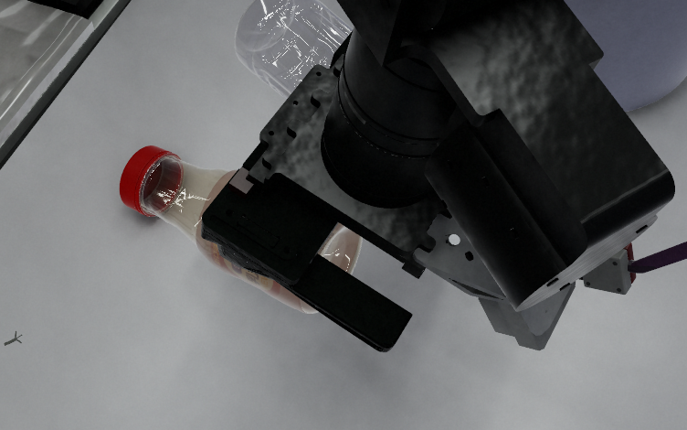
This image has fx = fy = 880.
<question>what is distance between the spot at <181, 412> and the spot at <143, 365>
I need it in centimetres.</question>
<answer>3.6 cm</answer>
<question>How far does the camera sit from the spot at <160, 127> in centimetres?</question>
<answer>59.2 cm</answer>
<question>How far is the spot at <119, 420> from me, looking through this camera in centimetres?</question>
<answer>48.6 cm</answer>
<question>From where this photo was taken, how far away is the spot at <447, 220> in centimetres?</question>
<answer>38.8 cm</answer>
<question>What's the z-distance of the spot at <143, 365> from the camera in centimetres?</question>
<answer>50.3 cm</answer>
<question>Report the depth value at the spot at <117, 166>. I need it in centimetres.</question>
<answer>57.4 cm</answer>
